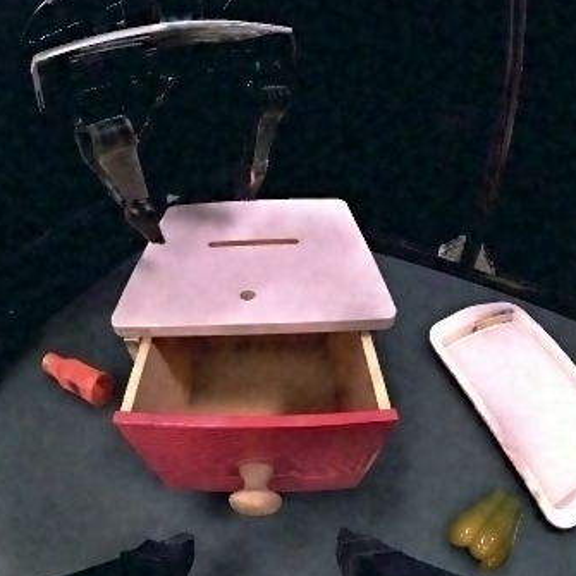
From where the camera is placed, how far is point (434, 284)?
1.189ft

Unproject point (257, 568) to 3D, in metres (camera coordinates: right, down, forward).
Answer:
(-0.015, 0.164, 0.145)

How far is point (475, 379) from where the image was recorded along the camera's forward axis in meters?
0.25

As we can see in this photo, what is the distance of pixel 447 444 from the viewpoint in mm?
209

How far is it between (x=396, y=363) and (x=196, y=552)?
21.5cm

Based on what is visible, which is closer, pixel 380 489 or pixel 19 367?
pixel 380 489

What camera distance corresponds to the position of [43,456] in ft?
0.61

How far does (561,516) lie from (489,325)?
20.4 cm

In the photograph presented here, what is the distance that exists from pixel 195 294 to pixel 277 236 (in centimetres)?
7.5

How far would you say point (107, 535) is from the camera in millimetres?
149

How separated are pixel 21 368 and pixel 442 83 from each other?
0.53 meters

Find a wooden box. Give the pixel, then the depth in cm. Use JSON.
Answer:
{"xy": [236, 315], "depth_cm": 16.0}

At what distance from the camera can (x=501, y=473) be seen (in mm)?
185

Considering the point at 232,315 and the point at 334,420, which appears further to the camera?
the point at 232,315

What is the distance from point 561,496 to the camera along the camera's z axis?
0.16 meters

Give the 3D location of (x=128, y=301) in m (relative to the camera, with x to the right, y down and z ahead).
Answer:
(-0.088, 0.007, 0.167)

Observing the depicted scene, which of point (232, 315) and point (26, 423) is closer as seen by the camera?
point (232, 315)

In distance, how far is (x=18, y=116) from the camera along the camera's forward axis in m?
0.33

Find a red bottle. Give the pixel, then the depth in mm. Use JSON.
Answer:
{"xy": [69, 373], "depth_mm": 222}
